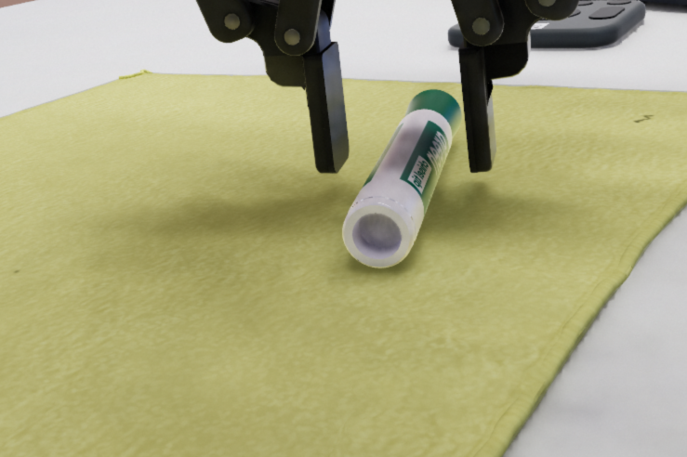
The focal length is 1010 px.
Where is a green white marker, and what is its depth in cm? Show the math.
Pixel: (415, 146)
Opposite edges: (370, 173), (429, 202)
Apparent size = sqrt((429 - 370)^2 + (202 - 173)^2) = 66 px
Real size: about 1.8 cm
Distance = focal length * real size / apparent size = 1010 * 1.8 / 66 = 27.5 cm
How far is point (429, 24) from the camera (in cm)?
60.4
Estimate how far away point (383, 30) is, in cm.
60.3
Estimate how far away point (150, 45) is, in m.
0.642
